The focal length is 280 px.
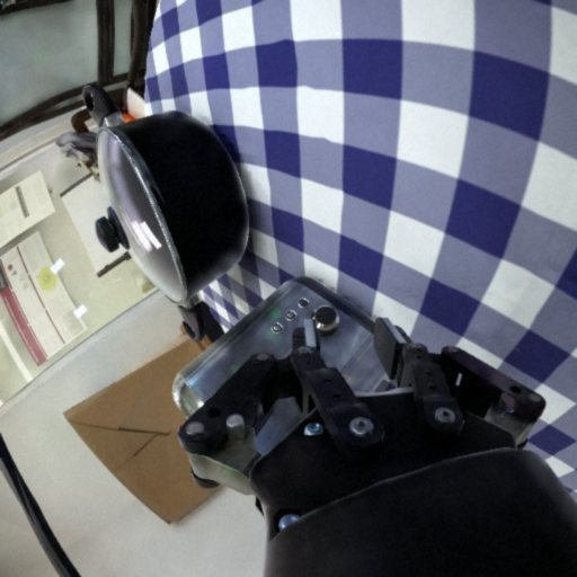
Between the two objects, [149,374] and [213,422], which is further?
[149,374]

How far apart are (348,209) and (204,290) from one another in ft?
1.480

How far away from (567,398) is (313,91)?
0.318 meters

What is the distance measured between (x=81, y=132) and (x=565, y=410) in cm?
131.8

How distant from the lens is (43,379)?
0.853m

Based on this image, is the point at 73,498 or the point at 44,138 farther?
the point at 44,138

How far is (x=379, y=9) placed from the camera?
10.4 centimetres

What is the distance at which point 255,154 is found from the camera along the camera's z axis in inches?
10.12

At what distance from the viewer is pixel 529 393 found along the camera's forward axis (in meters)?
0.075

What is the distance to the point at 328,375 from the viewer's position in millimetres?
97

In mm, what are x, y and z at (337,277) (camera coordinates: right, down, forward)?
(48, -11, 274)

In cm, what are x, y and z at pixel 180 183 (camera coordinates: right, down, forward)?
(-9.7, -9.5, 23.0)

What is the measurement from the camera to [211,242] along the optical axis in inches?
10.75

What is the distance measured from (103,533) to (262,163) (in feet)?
5.188

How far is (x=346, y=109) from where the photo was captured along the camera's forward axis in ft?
0.548

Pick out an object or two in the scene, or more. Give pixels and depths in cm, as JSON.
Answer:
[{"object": "glass pot lid", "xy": [124, 186], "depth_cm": 22.4}, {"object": "black cooking pot", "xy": [192, 201], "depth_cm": 24.0}]

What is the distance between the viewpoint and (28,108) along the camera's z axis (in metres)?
0.450

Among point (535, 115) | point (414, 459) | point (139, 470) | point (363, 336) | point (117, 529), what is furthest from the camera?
point (117, 529)
